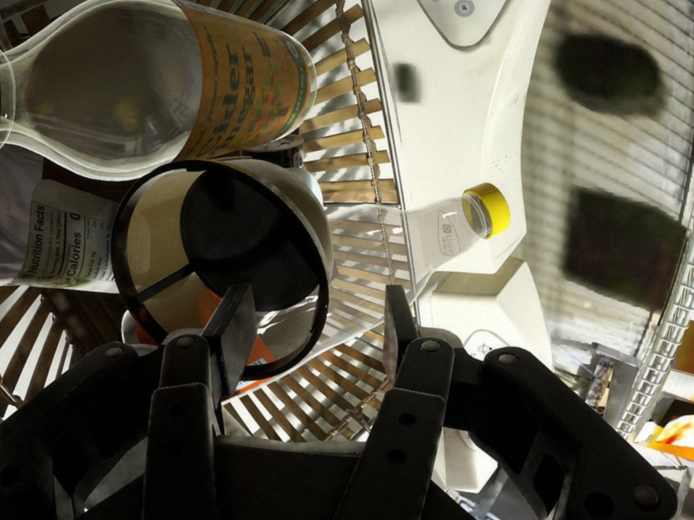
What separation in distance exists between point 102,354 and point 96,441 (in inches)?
0.97

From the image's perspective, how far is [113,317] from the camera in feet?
0.733

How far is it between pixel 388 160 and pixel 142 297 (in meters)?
0.159

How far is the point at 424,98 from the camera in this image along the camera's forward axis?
1.144 ft

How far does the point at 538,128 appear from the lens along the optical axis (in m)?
0.610

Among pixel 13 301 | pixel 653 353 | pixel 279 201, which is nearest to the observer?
pixel 279 201

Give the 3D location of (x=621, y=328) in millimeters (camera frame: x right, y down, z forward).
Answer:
(601, 150, 710)

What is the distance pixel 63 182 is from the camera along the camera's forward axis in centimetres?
11.7

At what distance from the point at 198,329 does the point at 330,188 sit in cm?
17.1

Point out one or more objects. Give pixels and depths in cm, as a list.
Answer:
- brown wicker basket (349, 188): 25.7 cm
- vinegar bottle (200, 70): 10.9 cm

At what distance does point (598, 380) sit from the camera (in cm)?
79.4

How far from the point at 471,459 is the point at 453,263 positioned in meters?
0.501

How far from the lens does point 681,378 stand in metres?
0.355

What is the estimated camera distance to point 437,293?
49.2 centimetres

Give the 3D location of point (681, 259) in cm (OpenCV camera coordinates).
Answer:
(56.5, -0.2, 50.0)

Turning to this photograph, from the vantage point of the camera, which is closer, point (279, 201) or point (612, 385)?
point (279, 201)

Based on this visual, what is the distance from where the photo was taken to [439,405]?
6.8cm

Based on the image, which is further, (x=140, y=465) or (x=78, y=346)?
(x=78, y=346)
